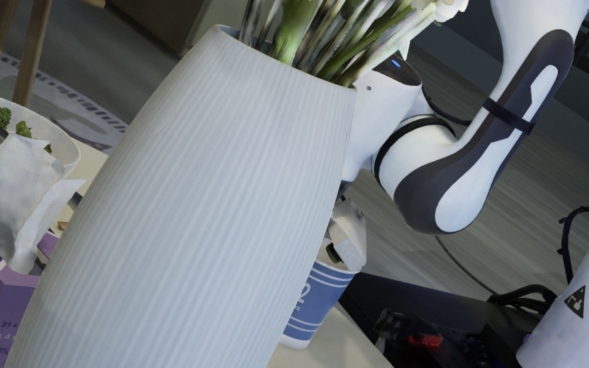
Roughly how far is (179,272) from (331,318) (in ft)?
2.858

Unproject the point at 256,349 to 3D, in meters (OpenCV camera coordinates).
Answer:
(-0.029, 0.125, 1.309)

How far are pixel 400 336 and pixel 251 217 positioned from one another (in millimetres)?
923

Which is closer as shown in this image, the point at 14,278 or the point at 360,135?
the point at 14,278

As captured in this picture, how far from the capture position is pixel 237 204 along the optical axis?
124.0 centimetres

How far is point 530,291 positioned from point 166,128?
123.0cm

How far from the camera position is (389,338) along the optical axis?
6.993 ft

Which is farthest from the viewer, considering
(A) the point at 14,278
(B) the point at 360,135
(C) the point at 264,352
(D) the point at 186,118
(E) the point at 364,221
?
(E) the point at 364,221

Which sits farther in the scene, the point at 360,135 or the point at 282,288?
the point at 360,135

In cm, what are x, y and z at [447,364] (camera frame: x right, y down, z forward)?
(18.9, 22.4, 214.0)

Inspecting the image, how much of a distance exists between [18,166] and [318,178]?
15.90 inches

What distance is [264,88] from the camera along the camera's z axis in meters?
1.230

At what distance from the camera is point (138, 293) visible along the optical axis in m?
1.250

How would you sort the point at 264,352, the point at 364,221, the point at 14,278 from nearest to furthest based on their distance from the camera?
1. the point at 264,352
2. the point at 14,278
3. the point at 364,221

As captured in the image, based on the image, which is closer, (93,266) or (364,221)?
(93,266)

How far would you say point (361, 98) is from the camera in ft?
5.925

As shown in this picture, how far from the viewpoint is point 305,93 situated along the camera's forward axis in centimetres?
124.2

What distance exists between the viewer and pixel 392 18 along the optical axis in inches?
49.16

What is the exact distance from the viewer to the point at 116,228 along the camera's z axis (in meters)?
1.245

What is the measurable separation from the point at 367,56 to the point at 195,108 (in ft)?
0.443

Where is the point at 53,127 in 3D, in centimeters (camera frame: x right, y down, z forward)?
(-29.1, -6.8, 207.8)

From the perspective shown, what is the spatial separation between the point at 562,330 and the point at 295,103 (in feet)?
3.133

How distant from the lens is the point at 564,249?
7.315 feet
